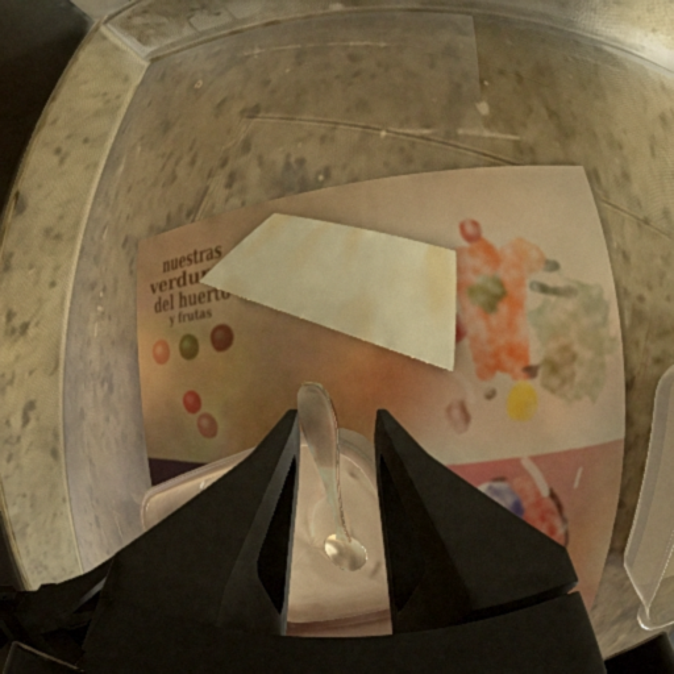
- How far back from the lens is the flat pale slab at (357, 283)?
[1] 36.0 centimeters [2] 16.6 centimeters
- [2] 16.6 centimeters
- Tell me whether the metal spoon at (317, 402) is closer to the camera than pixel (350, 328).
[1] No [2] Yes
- [2] Yes
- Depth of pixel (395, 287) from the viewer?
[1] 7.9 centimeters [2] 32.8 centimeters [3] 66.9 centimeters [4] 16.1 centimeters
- [4] 16.1 centimeters
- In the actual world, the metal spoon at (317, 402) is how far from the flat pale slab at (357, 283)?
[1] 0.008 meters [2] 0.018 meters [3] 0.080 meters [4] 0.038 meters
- [3] 0.080 meters
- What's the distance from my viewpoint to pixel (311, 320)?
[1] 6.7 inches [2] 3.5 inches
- [1] 6.7 inches
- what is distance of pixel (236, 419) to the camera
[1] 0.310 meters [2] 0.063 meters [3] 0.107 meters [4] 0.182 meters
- [4] 0.182 meters
